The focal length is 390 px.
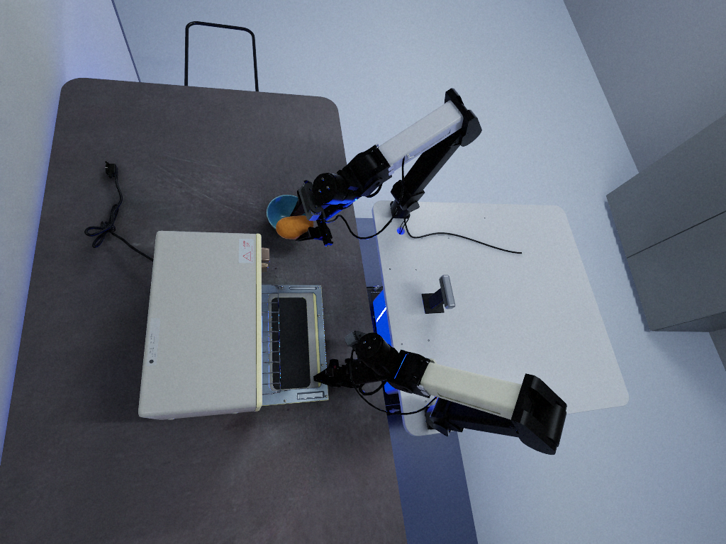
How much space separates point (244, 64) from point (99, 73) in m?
1.013

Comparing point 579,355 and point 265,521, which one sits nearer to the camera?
point 265,521

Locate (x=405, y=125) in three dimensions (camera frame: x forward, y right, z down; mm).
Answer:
(2377, 259, -905)

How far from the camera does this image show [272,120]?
1.215 m

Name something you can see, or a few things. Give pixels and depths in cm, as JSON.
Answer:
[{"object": "black power cord", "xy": [110, 167], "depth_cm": 99.9}, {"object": "white toaster oven", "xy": [211, 303], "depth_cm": 75.8}]

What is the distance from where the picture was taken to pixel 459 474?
5.501ft

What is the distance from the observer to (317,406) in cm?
93.0

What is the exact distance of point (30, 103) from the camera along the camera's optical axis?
0.929 m

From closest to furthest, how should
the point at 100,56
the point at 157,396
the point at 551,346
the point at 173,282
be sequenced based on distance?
the point at 157,396
the point at 173,282
the point at 551,346
the point at 100,56

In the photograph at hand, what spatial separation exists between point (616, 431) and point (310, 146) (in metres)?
2.008

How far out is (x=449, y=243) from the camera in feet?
3.965

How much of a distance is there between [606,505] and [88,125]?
8.206ft

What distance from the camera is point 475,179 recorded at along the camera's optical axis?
234.9 cm

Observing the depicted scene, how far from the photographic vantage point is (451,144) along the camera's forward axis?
2.939ft

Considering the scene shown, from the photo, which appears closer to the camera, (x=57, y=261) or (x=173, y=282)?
(x=173, y=282)

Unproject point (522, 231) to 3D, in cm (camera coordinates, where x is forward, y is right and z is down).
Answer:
(129.8, 53.5, -13.5)

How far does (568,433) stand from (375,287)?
1.184 m

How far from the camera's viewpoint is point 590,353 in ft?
3.883
